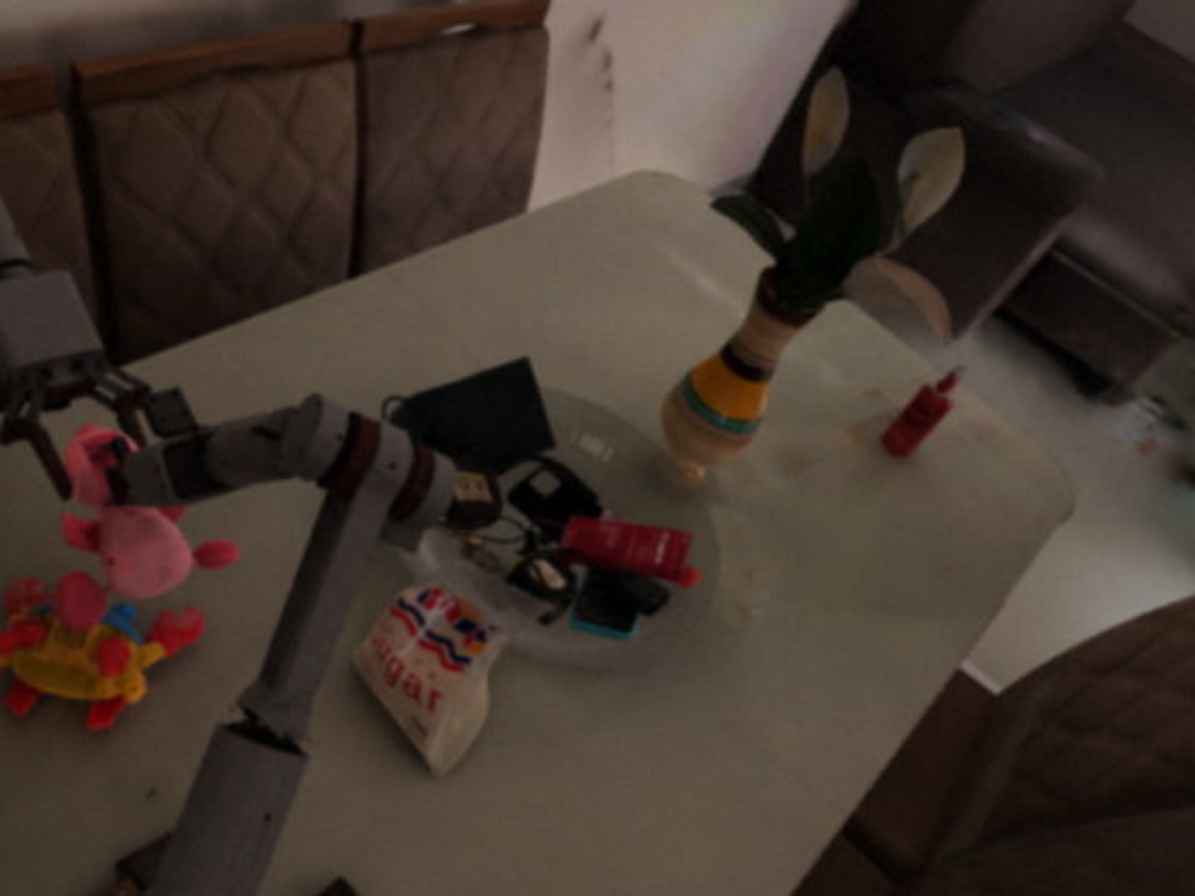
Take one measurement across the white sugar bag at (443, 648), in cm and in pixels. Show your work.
Real span: about 16.3 cm
Edges: (398, 722), (489, 573)
Apparent span = sqrt((489 - 398)^2 + (722 - 573)^2) = 175 px
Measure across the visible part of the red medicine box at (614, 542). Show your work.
Real span: about 13.8 cm
Edges: (564, 531), (686, 559)
Apparent span = sqrt((686 - 564)^2 + (559 - 531)^2) = 125 px
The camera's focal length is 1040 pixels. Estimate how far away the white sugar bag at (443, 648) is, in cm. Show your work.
Distance from the camera = focal length * real span / apparent span = 1040 * 16.3 / 175 = 96.9 cm
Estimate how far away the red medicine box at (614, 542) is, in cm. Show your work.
Distance from the camera = focal length * real span / apparent span = 1040 * 13.8 / 125 = 114.8 cm
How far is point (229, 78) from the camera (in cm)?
138.0
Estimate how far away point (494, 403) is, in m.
1.21
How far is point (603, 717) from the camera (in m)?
1.08
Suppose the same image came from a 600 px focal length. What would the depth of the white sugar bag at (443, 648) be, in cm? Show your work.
Distance from the camera = focal length * real span / apparent span = 600 * 16.3 / 175 = 55.9 cm
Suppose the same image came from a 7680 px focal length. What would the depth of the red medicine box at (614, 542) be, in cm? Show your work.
Distance from the camera = focal length * real span / apparent span = 7680 * 13.8 / 125 = 847.9 cm
